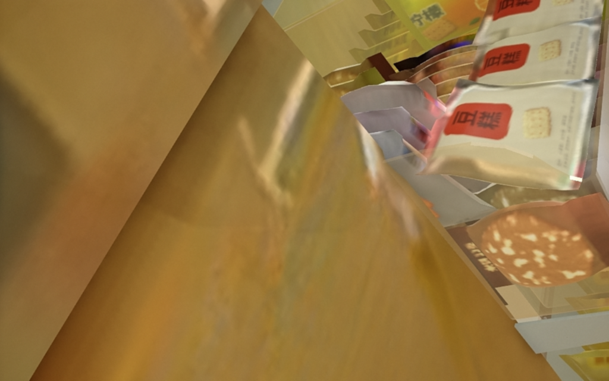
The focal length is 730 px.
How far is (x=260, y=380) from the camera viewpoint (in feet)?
0.99

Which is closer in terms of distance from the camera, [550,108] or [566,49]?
[550,108]

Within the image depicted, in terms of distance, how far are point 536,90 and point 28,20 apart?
0.967 feet

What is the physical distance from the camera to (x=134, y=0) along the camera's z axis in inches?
10.51

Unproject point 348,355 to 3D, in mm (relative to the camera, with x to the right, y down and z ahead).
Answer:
(21, 77, 343)

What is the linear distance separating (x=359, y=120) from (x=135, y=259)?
19.1 cm

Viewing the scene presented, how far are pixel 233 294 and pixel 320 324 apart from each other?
5.3cm

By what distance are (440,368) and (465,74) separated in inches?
9.63

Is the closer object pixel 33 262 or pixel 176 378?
pixel 33 262

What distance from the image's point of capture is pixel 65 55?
0.24 metres

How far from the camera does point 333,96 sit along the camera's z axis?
0.37 metres

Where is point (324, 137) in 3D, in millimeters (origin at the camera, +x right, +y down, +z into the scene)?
(10, -26, 360)

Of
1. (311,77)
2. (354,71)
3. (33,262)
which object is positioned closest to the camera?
(33,262)

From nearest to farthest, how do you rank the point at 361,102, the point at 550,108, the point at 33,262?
1. the point at 33,262
2. the point at 550,108
3. the point at 361,102

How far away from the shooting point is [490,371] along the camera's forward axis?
16.89 inches

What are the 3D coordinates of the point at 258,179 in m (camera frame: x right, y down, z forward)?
(-0.020, -0.005, 0.322)

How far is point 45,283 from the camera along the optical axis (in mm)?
216

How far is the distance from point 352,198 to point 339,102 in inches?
1.98

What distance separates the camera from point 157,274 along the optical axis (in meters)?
0.28

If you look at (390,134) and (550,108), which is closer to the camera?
(390,134)

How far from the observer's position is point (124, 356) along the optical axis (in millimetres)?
260

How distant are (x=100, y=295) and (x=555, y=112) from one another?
0.27 metres

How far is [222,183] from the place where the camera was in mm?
307
